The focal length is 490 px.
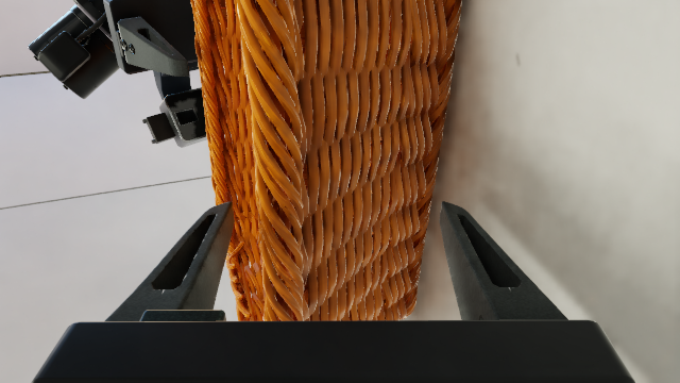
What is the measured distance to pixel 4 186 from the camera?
717 mm

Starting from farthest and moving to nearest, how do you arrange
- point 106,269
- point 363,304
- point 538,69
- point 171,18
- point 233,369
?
point 106,269 → point 171,18 → point 363,304 → point 538,69 → point 233,369

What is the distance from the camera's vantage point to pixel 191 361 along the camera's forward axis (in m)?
0.089

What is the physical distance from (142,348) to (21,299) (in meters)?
0.596

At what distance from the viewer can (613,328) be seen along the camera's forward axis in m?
0.136

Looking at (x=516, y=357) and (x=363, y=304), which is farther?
(x=363, y=304)

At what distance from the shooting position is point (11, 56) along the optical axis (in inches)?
36.62

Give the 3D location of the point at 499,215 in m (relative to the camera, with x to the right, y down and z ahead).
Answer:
(0.058, 0.009, 0.178)

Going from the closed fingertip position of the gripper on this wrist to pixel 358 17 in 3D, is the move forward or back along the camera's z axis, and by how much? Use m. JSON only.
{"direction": "back", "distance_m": 0.025}

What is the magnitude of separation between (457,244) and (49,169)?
0.770 meters

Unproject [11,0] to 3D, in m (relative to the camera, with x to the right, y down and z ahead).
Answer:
(-0.586, -0.340, 0.876)

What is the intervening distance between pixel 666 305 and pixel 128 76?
102.5 centimetres

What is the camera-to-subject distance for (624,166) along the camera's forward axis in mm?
124

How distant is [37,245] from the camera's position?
0.639m

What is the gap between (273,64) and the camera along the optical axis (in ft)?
0.430

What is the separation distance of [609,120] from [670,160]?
19 millimetres

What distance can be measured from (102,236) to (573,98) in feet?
2.138

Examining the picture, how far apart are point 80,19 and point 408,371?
409 mm

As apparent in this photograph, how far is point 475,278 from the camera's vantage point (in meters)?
0.132

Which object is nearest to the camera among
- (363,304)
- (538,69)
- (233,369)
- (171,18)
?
(233,369)

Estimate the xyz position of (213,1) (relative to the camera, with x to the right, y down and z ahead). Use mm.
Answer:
(-76, -114, 295)

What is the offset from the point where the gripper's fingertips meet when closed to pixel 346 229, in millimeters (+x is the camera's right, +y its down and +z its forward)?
(4, 6, 16)

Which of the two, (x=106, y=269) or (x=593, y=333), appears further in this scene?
(x=106, y=269)

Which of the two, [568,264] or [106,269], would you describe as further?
[106,269]

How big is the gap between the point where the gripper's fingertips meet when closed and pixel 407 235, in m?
0.061

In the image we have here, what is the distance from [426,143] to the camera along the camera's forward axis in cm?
20.1

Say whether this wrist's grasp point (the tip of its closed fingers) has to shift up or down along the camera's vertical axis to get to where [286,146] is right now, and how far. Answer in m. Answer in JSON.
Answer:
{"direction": "up", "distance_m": 0.023}
